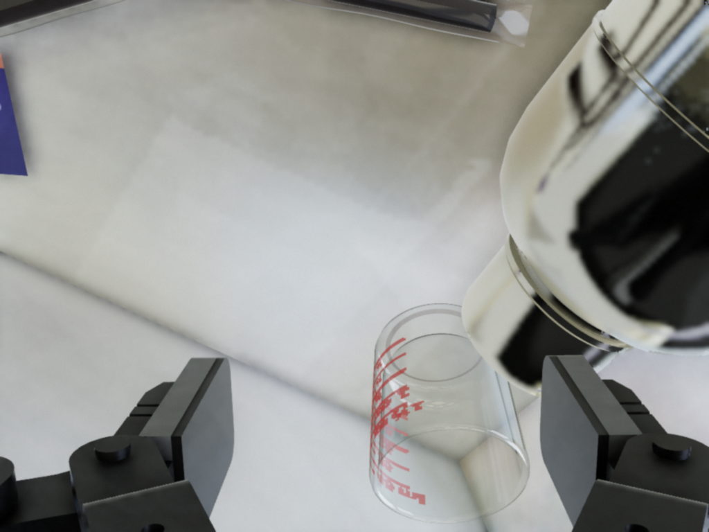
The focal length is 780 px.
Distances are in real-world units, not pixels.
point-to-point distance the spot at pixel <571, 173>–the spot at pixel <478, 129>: 2.3 inches
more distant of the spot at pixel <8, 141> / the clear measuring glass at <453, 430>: the clear measuring glass at <453, 430>
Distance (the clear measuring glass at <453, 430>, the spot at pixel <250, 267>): 3.3 inches
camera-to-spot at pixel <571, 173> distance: 6.0 inches
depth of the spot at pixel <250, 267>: 9.3 inches
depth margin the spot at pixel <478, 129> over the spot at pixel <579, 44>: 1.7 inches
